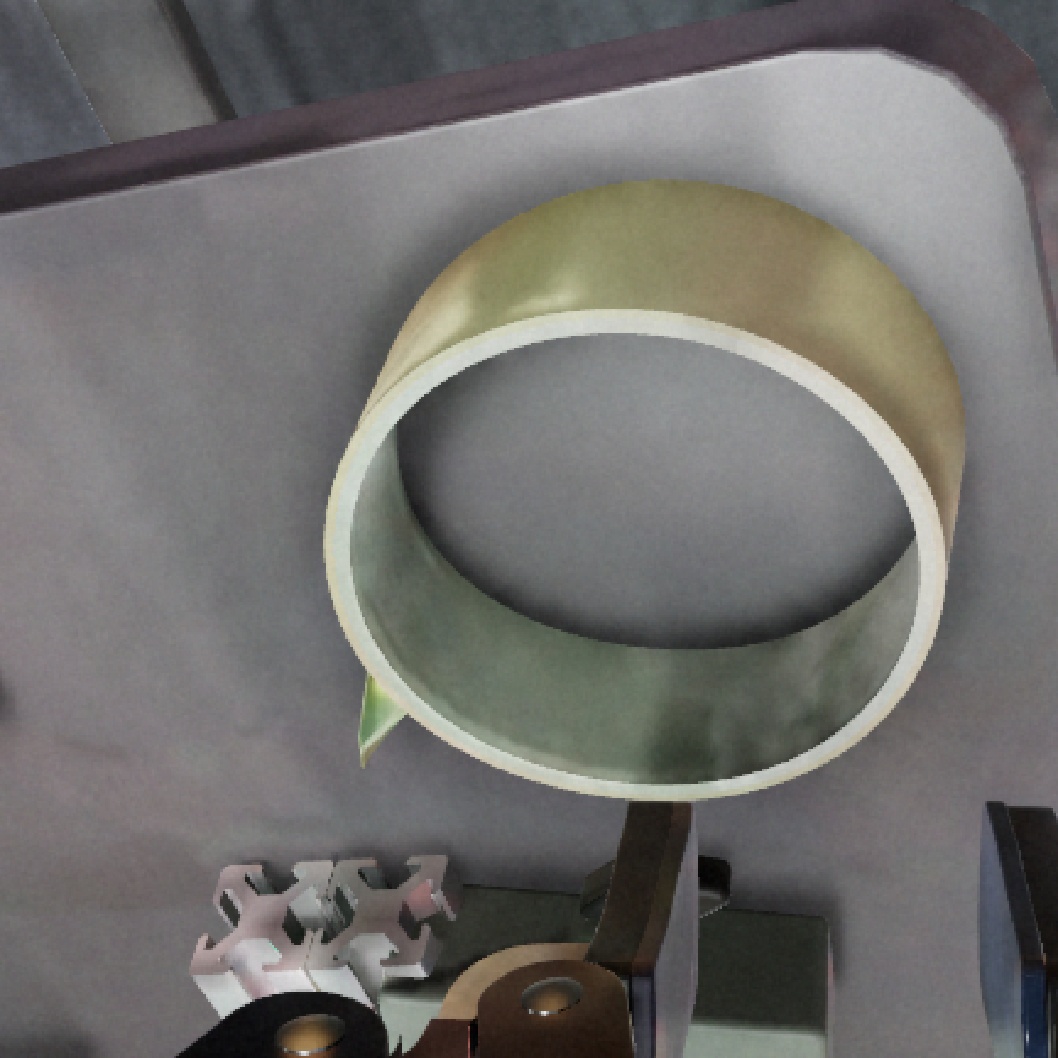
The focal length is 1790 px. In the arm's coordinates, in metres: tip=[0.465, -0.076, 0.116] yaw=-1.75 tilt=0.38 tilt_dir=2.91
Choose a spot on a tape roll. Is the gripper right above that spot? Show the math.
Tape roll: at (718, 255)
Spot straight below the gripper: (843, 445)
Offset right in the image ≈ -0.016 m
Offset up in the image ≈ 0.037 m
Image right, in the arm's axes = (cos(yaw), sin(yaw)) = (cos(-1.75), sin(-1.75)) = (-0.178, -0.984)
Image up, in the arm's axes = (-sin(yaw), cos(yaw)) = (0.984, -0.178)
Move = offset right * image right + offset up * image up = -0.016 * (-0.178, -0.984) + 0.037 * (0.984, -0.178) = (0.039, 0.009) m
New position = tip + move = (0.465, -0.076) + (0.039, 0.009) = (0.504, -0.067) m
Length of the move = sqrt(0.039^2 + 0.009^2) = 0.040 m
Lined up (within 0.02 m)? 0.040 >= 0.02, so no
